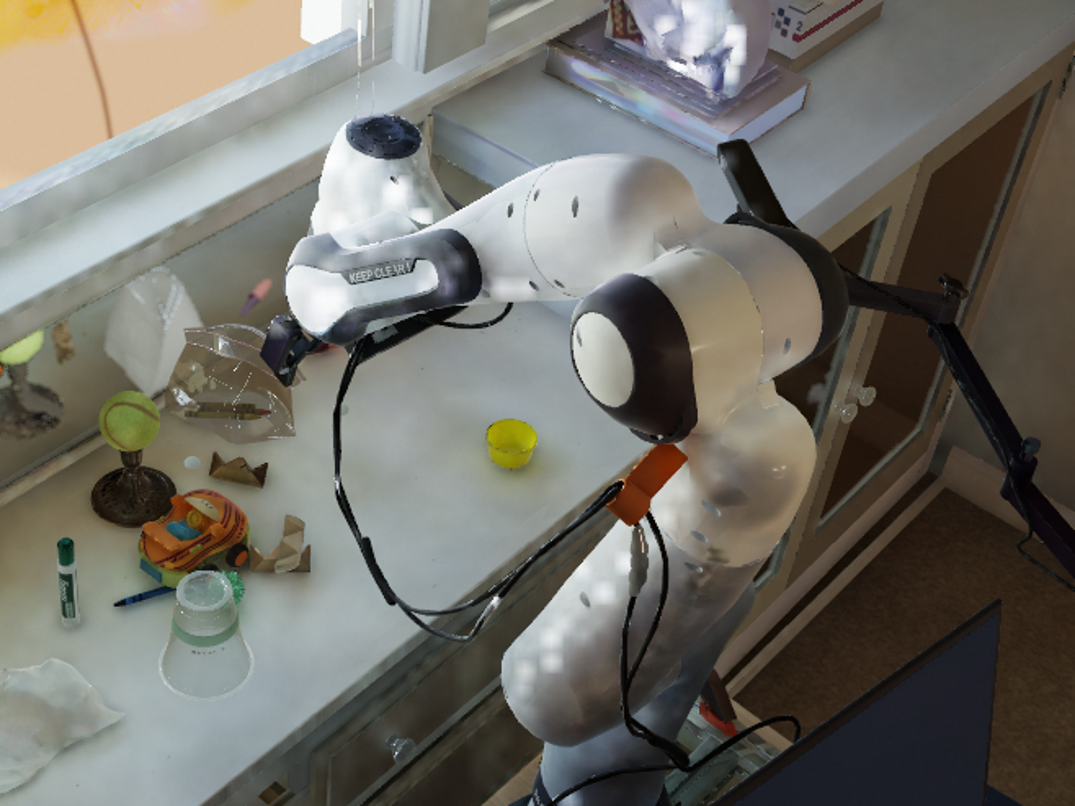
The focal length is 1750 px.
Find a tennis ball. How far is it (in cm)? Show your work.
Location: (129, 417)
Edges: (129, 390), (129, 451)
Span in pixels = 451 - 390 = 61 px
Physical span ≈ 6.4 cm
Depth = focal length * physical span / span in pixels = 1750 * 6.4 / 61 = 183.6 cm
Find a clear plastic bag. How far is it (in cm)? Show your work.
Location: (224, 394)
Edges: (175, 367), (292, 397)
Span in pixels = sqrt((292 - 175)^2 + (397 - 367)^2) = 121 px
Physical span ≈ 14.3 cm
Depth = focal length * physical span / span in pixels = 1750 * 14.3 / 121 = 206.8 cm
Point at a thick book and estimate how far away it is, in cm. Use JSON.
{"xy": [731, 126], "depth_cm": 214.2}
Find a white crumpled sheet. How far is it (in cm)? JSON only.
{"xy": [33, 720], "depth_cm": 167.4}
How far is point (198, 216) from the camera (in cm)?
188.6
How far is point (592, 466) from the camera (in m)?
2.040
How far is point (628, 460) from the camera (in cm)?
205.3
